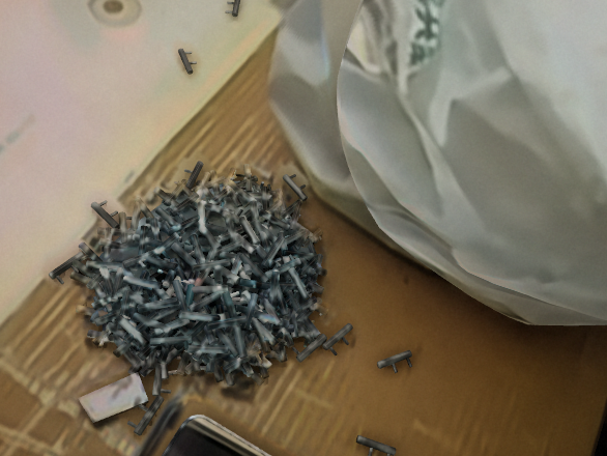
Report the point-to-point distance between the small whitish rectangle at 122,399 and point 78,378. [mm] Tell me briefly.
=> Between the small whitish rectangle at 122,399 and point 78,378, the distance is 27 millimeters.
Report the point-to-point distance between point 296,60 and point 86,286. [mm] Tell me briefly.
=> Between point 296,60 and point 86,286, the distance is 229 millimeters.
Report the point-to-point distance between point 219,25 and point 88,55. [mm] Tell me briefly.
=> Between point 219,25 and point 88,55, the distance is 99 millimeters.
